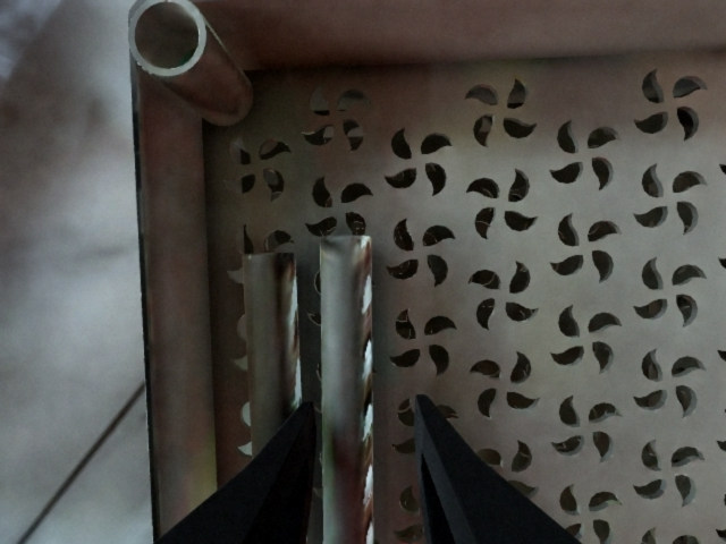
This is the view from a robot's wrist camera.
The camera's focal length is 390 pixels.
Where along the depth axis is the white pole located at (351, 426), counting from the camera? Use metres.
About 0.109 m
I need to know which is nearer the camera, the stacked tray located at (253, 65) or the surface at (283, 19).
The surface at (283, 19)
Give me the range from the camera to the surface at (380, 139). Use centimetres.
About 12.1 cm
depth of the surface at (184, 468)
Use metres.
About 0.106 m
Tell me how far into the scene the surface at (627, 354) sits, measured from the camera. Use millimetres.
About 121 mm
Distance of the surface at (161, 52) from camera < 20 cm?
Yes
